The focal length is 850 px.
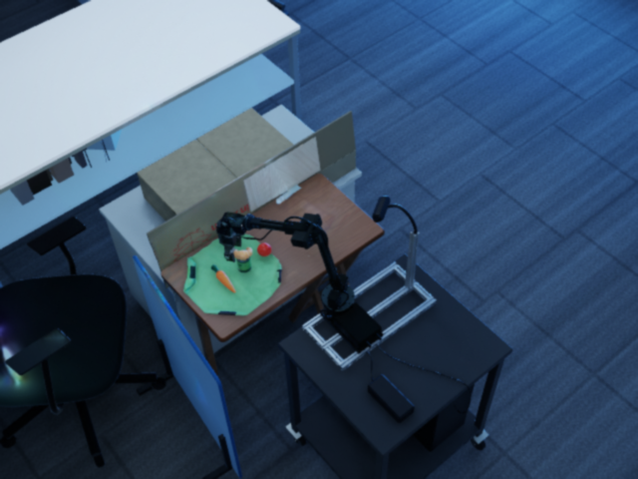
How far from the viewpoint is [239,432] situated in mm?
3128

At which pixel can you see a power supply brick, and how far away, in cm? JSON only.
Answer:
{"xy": [383, 388], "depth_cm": 244.5}

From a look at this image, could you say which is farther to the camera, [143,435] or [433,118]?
[433,118]

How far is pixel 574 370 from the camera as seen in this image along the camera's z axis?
3260mm

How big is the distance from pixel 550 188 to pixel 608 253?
0.416 m

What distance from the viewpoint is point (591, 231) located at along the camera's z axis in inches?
144.81

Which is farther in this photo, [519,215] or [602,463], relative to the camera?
[519,215]

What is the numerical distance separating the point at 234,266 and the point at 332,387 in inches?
20.45

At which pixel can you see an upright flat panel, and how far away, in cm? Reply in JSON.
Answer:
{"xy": [300, 162], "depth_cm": 288.6}

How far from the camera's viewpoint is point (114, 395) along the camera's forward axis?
127.21 inches

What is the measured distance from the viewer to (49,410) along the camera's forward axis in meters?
3.197

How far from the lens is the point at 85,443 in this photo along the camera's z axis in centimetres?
311.2

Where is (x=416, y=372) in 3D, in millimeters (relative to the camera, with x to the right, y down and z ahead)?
(288, 394, 2514)

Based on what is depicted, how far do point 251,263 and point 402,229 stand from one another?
44.94 inches

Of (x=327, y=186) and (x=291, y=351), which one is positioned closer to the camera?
(x=291, y=351)

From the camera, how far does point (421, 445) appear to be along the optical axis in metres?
2.925

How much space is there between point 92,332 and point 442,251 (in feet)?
4.968

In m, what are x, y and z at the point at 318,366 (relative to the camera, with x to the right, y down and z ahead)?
(-0.001, 0.379, 2.533)

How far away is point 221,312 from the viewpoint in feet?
8.562
